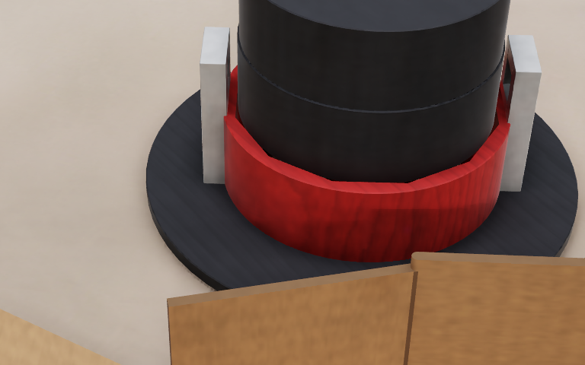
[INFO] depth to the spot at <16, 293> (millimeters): 322
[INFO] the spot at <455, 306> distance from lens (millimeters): 262
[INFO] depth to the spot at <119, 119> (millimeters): 381
